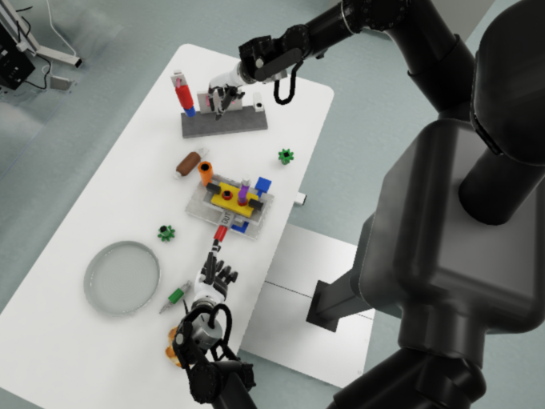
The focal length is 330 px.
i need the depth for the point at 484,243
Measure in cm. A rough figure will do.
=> Estimated at 44 centimetres.
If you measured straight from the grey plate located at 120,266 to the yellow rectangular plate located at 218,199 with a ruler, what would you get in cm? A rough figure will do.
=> approx 31 centimetres
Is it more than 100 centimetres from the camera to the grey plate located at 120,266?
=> no
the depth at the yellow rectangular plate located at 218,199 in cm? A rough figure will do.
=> I'd say 80 centimetres.
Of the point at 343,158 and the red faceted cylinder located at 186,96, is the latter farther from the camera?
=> no
